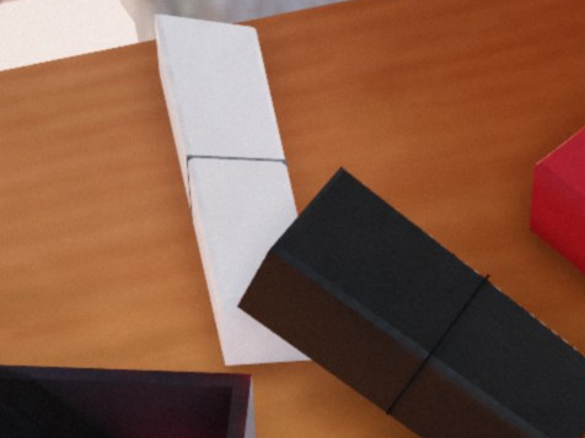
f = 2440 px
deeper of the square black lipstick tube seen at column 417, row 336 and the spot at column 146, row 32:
The spot at column 146, row 32
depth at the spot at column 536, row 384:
446 mm
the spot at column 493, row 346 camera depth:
448 mm
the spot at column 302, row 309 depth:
453 mm
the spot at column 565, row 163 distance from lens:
490 mm
